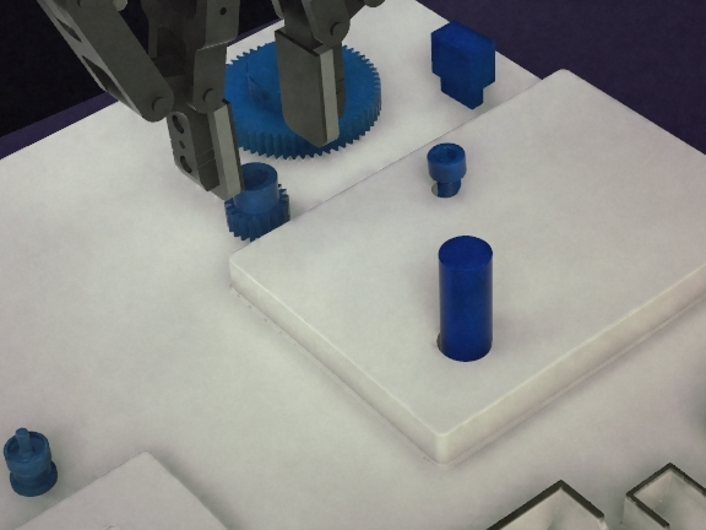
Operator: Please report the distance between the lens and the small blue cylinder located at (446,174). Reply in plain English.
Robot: It's 58.2 cm away.
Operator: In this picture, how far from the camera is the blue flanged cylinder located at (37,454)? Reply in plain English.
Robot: 51.4 cm, roughly.
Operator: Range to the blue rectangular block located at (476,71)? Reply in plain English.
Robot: I'd estimate 63.4 cm.
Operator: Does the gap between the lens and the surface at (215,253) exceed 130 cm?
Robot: No
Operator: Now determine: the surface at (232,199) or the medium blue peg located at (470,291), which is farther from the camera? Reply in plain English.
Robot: Probably the surface at (232,199).
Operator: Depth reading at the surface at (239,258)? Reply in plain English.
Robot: 57.2 cm.
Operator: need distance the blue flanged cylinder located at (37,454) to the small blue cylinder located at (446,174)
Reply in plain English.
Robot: About 16.4 cm, straight-line.
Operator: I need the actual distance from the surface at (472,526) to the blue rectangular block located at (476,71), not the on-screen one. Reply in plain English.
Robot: ~19.5 cm
